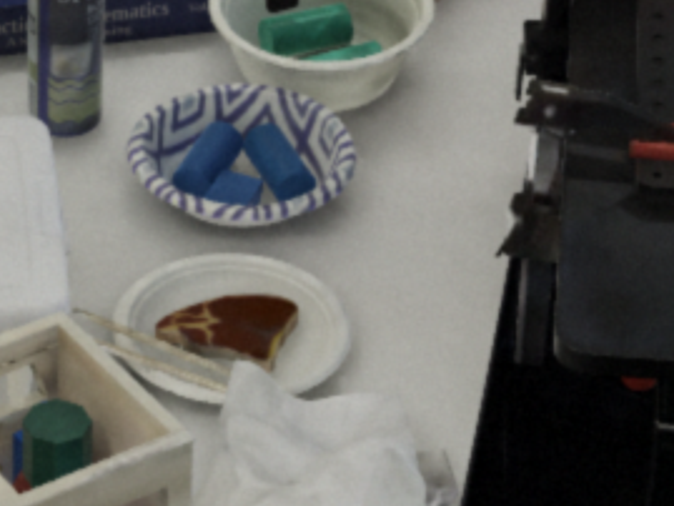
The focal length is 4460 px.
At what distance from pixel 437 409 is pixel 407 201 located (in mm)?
220

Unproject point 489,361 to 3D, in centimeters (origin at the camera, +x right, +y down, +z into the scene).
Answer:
(9.7, 6.9, 284.6)

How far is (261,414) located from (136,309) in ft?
0.498

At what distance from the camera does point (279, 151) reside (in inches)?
116.65

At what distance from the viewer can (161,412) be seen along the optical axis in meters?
2.565

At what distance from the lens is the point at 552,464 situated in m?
3.941

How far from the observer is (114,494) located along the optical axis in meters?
2.534

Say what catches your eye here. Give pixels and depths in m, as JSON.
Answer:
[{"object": "green cylinder", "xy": [314, 26], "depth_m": 3.084}, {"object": "spray bottle", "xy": [76, 28], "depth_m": 2.964}, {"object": "crumpled napkin", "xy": [301, 484], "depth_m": 2.689}]

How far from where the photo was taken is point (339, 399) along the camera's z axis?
275.5cm

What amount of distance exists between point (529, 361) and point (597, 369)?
262mm

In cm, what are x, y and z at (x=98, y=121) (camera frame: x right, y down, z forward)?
(-16.1, -8.9, 302.7)

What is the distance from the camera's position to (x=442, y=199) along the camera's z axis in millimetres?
2982

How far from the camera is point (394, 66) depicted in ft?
9.973

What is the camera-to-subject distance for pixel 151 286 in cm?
286.5
